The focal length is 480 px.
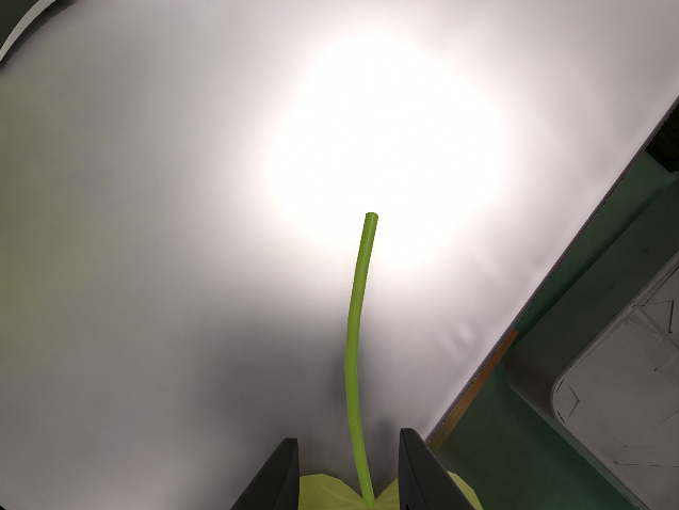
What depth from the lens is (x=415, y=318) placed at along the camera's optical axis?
0.13m

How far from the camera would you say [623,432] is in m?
0.66

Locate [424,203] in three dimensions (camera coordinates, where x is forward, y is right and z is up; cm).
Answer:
(12.9, 2.3, 1.4)

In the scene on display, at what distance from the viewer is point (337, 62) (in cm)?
13.0

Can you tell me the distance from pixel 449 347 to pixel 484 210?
0.124ft

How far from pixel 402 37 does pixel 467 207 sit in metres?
0.05

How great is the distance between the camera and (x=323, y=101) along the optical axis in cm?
13.0

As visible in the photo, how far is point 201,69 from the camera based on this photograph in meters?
0.13

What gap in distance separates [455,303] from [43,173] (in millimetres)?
116

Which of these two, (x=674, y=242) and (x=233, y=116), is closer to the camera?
(x=233, y=116)

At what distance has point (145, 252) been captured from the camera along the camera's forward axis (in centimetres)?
12.9

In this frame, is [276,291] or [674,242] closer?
[276,291]

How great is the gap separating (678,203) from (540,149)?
2.639ft

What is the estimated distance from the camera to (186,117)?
12.9 cm

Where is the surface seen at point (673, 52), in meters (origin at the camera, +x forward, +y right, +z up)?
(0.130, 0.090, 0.054)

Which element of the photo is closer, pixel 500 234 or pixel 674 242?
pixel 500 234

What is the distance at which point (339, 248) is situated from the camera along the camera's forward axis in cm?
12.9

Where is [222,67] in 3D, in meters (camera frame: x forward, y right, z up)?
(0.130, -0.031, 0.050)

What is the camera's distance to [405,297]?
12.9 cm

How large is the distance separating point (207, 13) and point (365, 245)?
7.5cm

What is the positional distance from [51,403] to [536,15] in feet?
0.55
